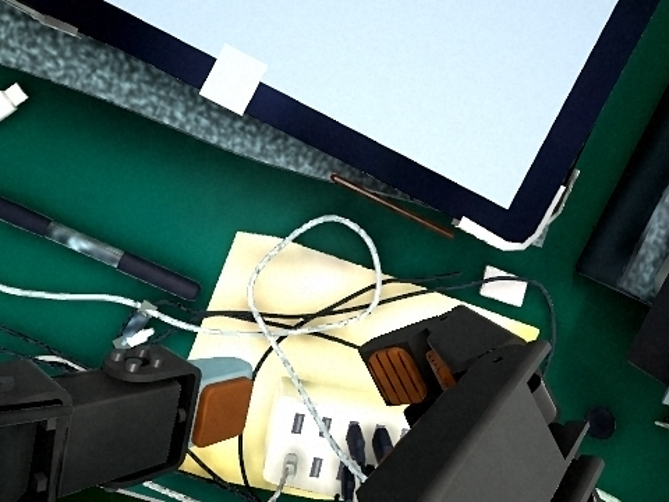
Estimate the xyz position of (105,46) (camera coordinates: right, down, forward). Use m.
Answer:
(-0.094, -0.083, 0.230)

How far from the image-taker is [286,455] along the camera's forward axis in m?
0.292

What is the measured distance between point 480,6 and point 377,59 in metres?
0.047

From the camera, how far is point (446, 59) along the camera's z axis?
0.227 meters

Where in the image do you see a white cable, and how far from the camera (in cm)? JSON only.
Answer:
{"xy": [258, 318], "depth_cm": 29.3}

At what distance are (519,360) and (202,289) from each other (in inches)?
8.76

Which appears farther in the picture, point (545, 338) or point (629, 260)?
point (545, 338)

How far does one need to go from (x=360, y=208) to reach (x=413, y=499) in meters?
0.232

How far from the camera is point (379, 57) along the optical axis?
0.736ft

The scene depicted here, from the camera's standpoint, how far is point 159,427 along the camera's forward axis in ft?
0.482

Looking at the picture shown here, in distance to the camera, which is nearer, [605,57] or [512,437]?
[512,437]

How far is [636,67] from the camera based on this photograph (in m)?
0.308

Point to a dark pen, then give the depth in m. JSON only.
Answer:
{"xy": [0, 208], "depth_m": 0.273}

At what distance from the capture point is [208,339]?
30.6 centimetres

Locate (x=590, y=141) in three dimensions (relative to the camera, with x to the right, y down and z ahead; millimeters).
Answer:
(143, -61, 313)

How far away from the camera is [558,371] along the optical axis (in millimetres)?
339

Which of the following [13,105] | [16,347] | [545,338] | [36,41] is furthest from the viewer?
[545,338]

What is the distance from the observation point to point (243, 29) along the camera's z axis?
217 millimetres

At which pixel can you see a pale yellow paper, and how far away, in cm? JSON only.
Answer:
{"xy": [293, 279], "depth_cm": 30.5}
